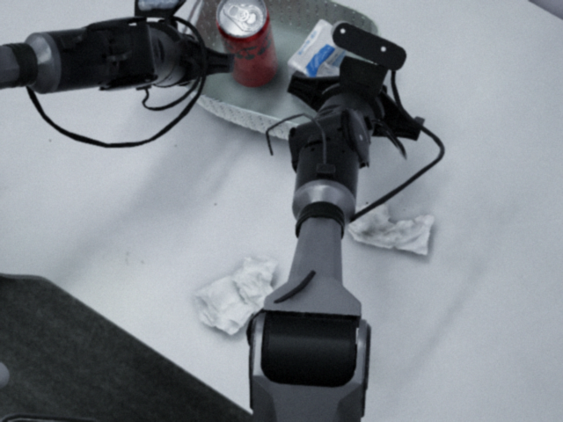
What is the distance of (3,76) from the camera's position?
130.4 centimetres

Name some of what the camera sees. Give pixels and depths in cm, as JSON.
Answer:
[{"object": "white crumpled tissue", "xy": [411, 241], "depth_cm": 159.5}]

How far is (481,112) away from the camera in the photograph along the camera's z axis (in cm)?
164.9

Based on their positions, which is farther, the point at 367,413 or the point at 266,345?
the point at 367,413

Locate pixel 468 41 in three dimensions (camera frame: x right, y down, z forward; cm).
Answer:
(21.4, -19.4, 167.5)

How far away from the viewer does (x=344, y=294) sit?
120.5cm

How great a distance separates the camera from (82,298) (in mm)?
1620

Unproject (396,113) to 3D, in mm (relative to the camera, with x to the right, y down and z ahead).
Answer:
(118, -100, 1507)

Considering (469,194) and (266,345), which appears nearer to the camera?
(266,345)

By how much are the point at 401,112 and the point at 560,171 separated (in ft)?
0.829

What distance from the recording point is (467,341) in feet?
5.171

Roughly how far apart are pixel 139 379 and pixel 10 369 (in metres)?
0.213

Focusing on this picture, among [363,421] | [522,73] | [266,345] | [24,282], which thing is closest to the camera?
[266,345]

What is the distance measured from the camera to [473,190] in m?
1.624

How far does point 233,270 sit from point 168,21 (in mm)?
293

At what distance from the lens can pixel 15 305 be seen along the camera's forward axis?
2.404 metres

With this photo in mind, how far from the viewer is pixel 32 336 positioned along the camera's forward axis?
93.97 inches

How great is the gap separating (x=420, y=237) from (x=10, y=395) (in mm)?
1004
